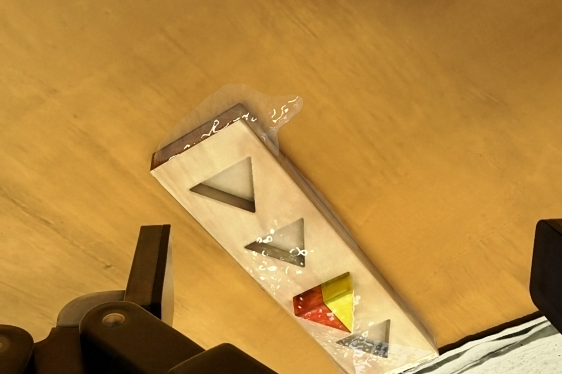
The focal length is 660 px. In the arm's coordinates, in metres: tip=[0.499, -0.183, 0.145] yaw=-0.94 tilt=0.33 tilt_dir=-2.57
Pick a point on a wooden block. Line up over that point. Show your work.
Wooden block: pixel (364, 339)
Going straight down, the gripper lands at: (291, 5)
Error right in the picture ≈ 0.051 m
Error up in the picture ≈ -0.192 m
Picture right, in the arm's axes = (cos(yaw), sin(yaw)) = (cos(-0.94), sin(-0.94)) = (0.590, -0.808)
Picture up, in the arm's axes = (-sin(yaw), cos(yaw)) = (0.808, 0.590)
Move = error right × picture right + error up × picture up = 0.051 × (0.590, -0.808) + (-0.192) × (0.808, 0.590) = (-0.125, -0.154) m
New position = tip + move = (0.499, -0.183) + (-0.125, -0.154) = (0.374, -0.337) m
Distance to move = √((-0.125)² + (-0.154)²) = 0.198 m
Lined up already (within 0.02 m)? 0.198 ≥ 0.02, so no
